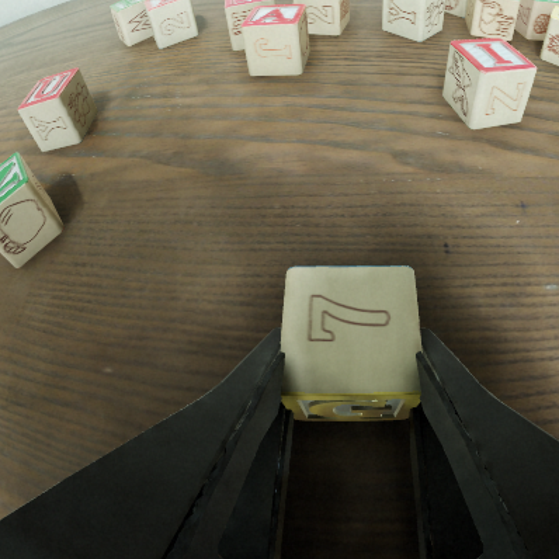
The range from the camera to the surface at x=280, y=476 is 3.2 inches.
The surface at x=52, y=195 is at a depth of 6.7 inches.
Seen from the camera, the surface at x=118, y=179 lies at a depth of 6.6 inches.
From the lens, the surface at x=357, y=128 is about 6.3 inches away.
